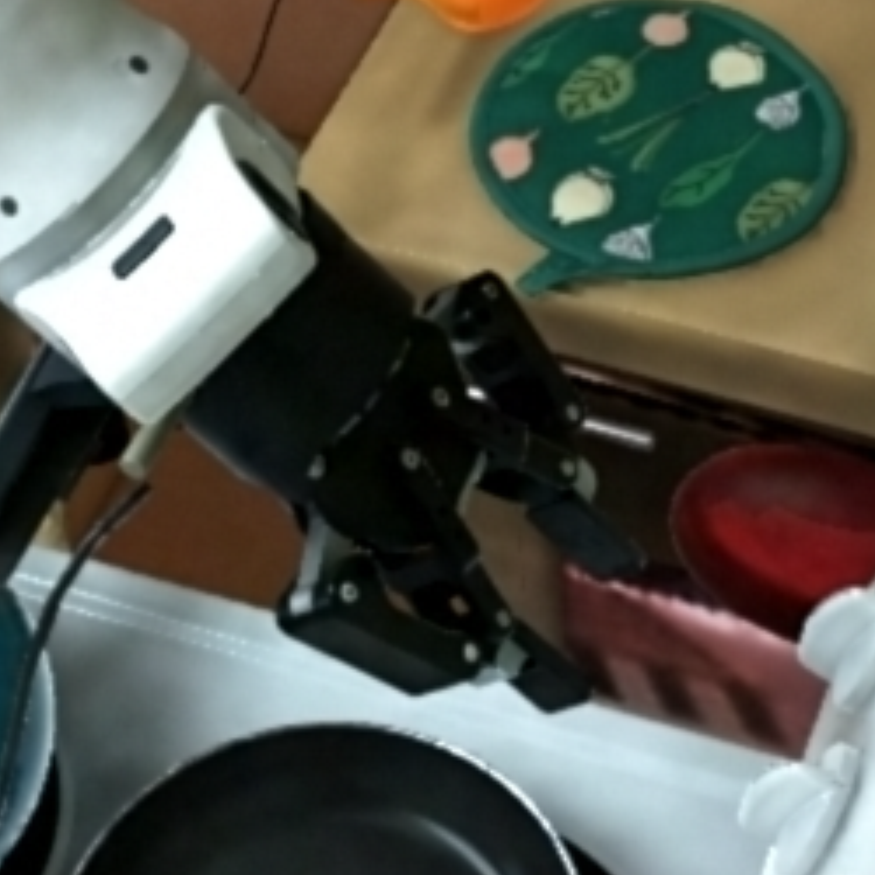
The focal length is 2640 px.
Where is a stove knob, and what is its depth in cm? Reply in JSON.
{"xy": [771, 803], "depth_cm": 87.0}
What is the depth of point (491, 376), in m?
0.842
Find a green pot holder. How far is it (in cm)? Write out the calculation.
Position in the image: (740, 117)
Edge pixels: (473, 159), (843, 115)
Size in the image = √((843 − 473)² + (159 − 115)²) = 373 px
Real size ≈ 18.8 cm
Depth = focal length × real size / size in the image = 2640 × 18.8 / 373 = 133.1 cm
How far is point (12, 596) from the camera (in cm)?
105.5
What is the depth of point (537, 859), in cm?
104.5
